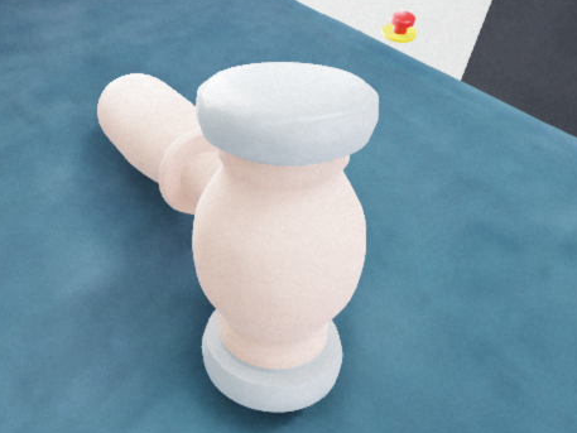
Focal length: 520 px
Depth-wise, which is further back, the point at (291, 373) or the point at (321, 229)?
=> point at (291, 373)
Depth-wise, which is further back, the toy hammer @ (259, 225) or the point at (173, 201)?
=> point at (173, 201)
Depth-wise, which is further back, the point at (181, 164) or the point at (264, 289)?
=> point at (181, 164)
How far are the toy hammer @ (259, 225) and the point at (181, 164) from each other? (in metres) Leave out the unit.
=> 0.045
